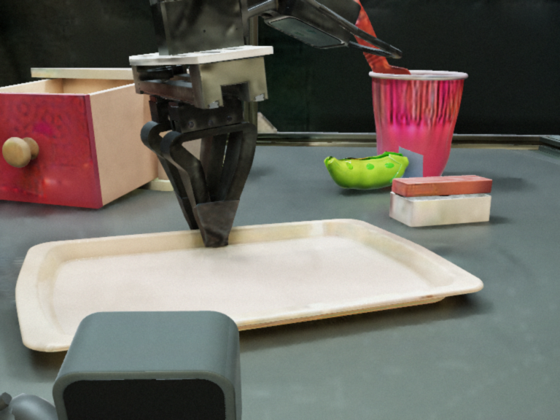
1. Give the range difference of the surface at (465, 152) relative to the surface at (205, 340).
Around 70.2 cm
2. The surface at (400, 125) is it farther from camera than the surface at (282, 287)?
Yes
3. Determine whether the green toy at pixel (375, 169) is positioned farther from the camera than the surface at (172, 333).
Yes
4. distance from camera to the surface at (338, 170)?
Around 56.1 cm
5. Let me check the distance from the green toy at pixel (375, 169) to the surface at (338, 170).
Around 4.0 cm
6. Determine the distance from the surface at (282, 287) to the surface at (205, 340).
Around 16.5 cm
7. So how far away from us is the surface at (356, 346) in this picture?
Around 26.1 cm
